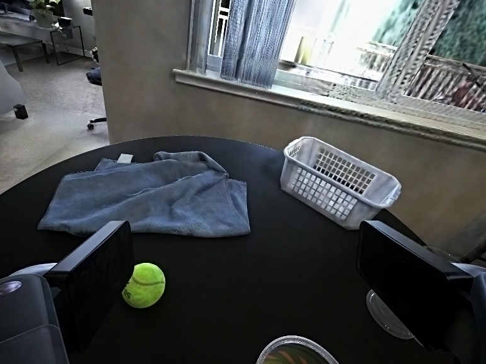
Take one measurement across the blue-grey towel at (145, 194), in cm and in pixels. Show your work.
True size ≈ 44.3 cm
Edge pixels: (53, 194), (246, 194)
Size in pixels = 246 − 53 = 193 px
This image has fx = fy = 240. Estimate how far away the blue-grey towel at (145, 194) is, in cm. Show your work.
Distance = focal length × true size / size in pixels = 240 × 44.3 / 193 = 55.1 cm
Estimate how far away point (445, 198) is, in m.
1.297
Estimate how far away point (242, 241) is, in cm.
54.1
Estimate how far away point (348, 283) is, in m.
0.503
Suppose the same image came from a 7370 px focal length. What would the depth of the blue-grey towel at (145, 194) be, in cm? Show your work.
Distance = focal length × true size / size in pixels = 7370 × 44.3 / 193 = 1691.7 cm
